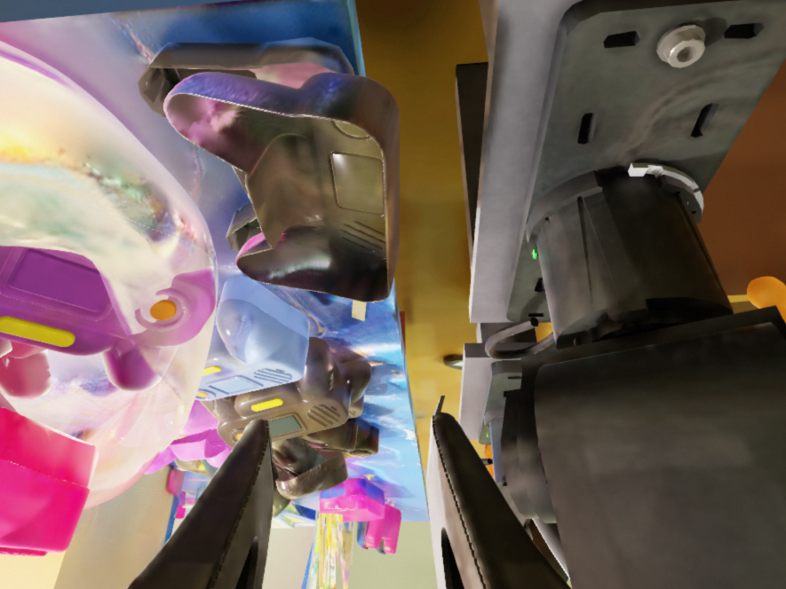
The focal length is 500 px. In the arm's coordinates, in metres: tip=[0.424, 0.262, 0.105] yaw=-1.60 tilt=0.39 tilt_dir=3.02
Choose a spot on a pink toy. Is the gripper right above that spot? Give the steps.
Pink toy: pixel (35, 506)
Spot straight below the gripper: (369, 135)
Error right in the picture ≈ -0.126 m
Error up in the picture ≈ -0.122 m
Picture right, in the arm's axes = (cos(yaw), sin(yaw)) = (cos(-1.60), sin(-1.60)) = (-0.029, -1.000)
Picture up, in the arm's axes = (-sin(yaw), cos(yaw)) = (1.000, -0.029)
Move = error right × picture right + error up × picture up = -0.126 × (-0.029, -1.000) + (-0.122) × (1.000, -0.029) = (-0.118, 0.130) m
Target = tip + move = (0.424, 0.262) + (-0.118, 0.130) = (0.306, 0.392) m
Length of the move = √((-0.118)² + 0.130²) = 0.176 m
Lined up (within 0.02 m)? 0.176 ≥ 0.02, so no
